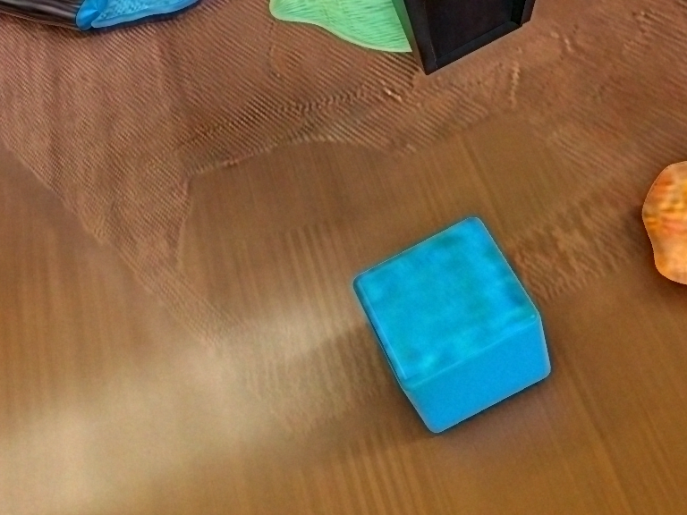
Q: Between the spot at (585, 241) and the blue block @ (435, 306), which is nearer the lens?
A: Of the blue block @ (435, 306) and the spot at (585, 241), the camera is closer to the blue block @ (435, 306).
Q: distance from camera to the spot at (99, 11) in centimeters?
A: Looking through the camera, the spot at (99, 11) is about 28.0 centimetres away.
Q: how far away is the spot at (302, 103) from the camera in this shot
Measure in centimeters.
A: By my estimate, the spot at (302, 103) is 23.9 centimetres from the camera.
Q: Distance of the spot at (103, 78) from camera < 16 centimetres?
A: nope
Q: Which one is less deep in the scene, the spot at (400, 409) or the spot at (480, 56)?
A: Weighing the spot at (400, 409) against the spot at (480, 56) for camera distance, the nearer is the spot at (400, 409).
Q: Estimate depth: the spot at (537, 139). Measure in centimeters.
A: From the viewpoint of this photo, the spot at (537, 139) is 20.9 centimetres away.
